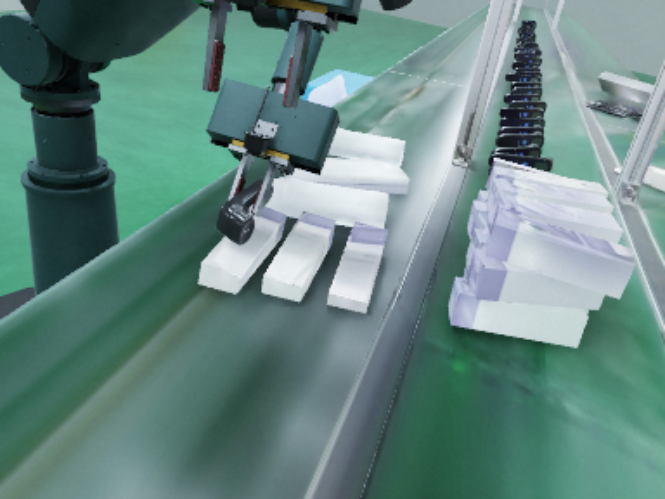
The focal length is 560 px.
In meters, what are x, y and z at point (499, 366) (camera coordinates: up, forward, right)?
(-0.134, 0.628, 0.191)

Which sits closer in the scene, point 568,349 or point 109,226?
point 568,349

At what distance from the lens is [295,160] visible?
71.3 cm

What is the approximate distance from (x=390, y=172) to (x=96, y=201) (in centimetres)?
54.9

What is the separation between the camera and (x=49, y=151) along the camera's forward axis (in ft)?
3.32

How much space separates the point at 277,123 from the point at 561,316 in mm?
421

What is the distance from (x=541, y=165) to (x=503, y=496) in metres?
0.92

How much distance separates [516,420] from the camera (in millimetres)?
556

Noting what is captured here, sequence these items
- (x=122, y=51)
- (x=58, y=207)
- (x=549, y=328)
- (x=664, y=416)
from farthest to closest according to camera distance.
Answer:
(x=58, y=207) > (x=122, y=51) > (x=549, y=328) > (x=664, y=416)

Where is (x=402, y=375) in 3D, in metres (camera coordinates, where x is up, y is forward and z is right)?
(-0.135, 0.596, 0.076)

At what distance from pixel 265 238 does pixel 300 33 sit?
0.34 meters

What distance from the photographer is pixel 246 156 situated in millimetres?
714

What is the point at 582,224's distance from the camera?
68.9 centimetres

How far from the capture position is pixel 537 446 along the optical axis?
529mm

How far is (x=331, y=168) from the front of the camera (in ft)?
3.31

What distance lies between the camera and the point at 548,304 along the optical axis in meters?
0.67

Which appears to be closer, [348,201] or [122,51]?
[348,201]
